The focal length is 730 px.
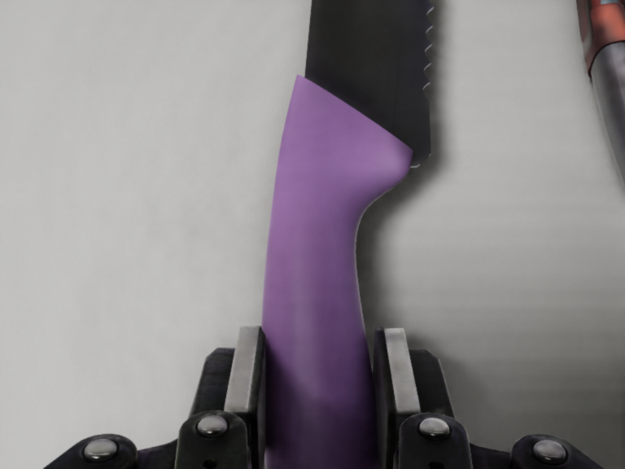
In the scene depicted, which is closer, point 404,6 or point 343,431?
point 343,431

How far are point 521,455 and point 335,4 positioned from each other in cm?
11.7

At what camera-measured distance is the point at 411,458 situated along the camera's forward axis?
0.119 metres

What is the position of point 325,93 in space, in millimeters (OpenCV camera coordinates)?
(3, -34, 176)

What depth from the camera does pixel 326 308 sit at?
0.522ft

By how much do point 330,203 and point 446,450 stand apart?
0.065m

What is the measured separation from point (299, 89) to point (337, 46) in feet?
0.049

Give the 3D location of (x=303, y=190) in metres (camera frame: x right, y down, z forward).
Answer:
(-0.002, -0.010, 0.167)

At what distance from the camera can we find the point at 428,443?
123mm

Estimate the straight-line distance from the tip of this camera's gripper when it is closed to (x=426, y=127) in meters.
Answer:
0.063

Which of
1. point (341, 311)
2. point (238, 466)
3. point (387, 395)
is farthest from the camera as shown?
point (341, 311)

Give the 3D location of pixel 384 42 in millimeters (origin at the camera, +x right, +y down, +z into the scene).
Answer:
(18, -48, 180)

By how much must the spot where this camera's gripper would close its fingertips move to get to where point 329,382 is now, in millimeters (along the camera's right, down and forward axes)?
(2, 0, -17)

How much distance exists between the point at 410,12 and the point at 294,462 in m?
0.111

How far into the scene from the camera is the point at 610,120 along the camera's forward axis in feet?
0.580

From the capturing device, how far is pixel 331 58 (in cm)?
18.0

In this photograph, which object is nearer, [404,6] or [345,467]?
[345,467]

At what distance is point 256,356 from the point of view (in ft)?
0.504

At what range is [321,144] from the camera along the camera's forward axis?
0.171 metres

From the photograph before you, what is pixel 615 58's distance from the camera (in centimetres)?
17.3

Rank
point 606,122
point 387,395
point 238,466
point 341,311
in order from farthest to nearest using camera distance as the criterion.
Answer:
point 606,122 → point 341,311 → point 387,395 → point 238,466

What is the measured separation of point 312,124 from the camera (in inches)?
6.83

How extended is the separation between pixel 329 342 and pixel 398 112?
0.059 meters

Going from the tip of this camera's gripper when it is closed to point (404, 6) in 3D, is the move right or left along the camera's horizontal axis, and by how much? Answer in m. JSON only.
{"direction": "right", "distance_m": 0.021}

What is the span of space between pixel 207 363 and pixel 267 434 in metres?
0.020

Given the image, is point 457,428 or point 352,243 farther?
point 352,243
